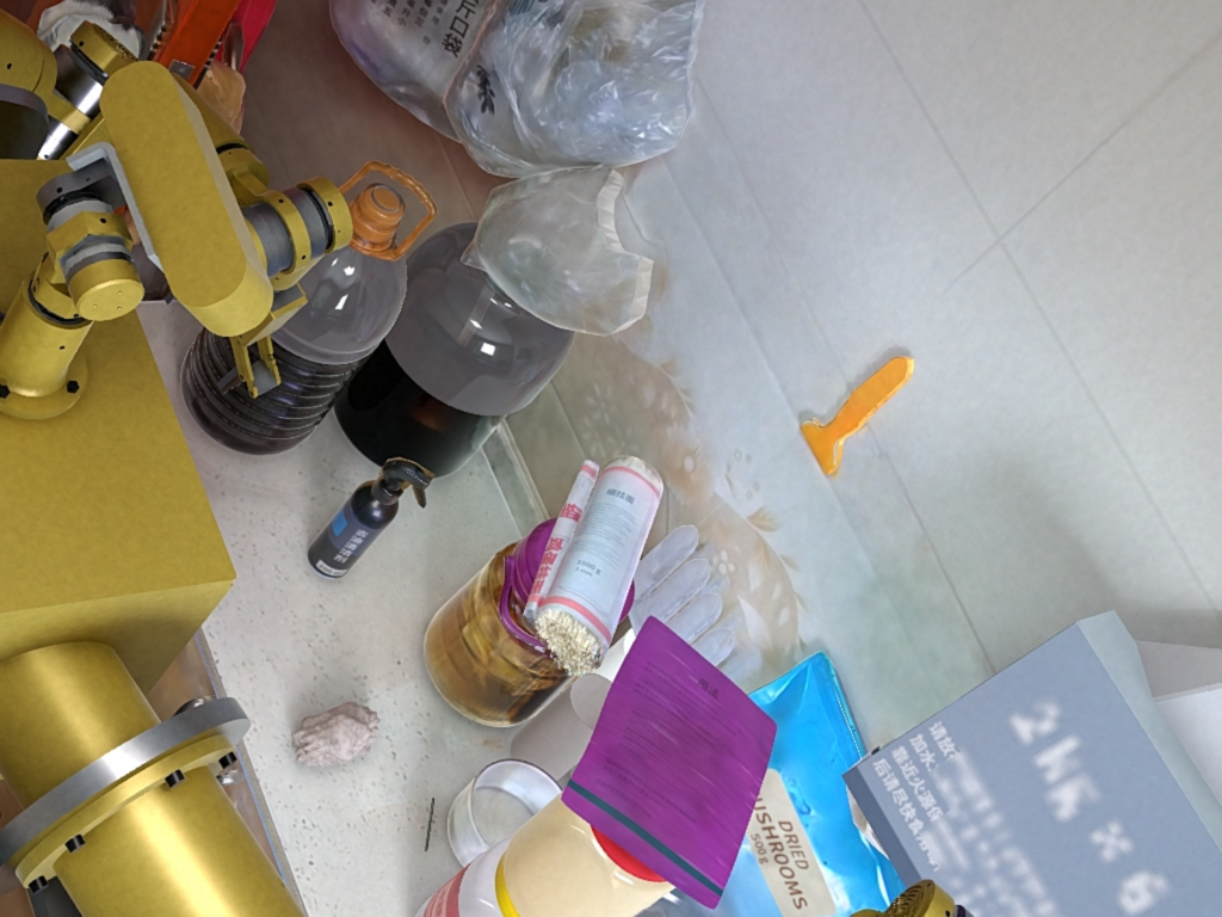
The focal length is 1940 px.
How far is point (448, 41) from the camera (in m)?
2.05
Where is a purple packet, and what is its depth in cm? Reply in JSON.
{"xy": [687, 805], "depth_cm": 165.1}
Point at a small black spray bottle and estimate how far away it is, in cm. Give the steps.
Pixel: (350, 528)
Endpoints: (333, 516), (369, 546)
Size in pixels = √((369 - 333)² + (546 - 516)²) = 47 px
Real size ≈ 5.0 cm
Depth = focal length · real size / size in pixels = 1940 · 5.0 / 47 = 206.4 cm
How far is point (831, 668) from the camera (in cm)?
188.4
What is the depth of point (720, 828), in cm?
166.2
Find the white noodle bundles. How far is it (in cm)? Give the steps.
Pixel: (605, 540)
Endpoints: (546, 547), (633, 577)
Size in pixels = √((633 - 546)² + (577 - 547)²) = 92 px
Real size ≈ 9.3 cm
Depth = focal length · real size / size in pixels = 1940 · 9.3 / 92 = 196.1 cm
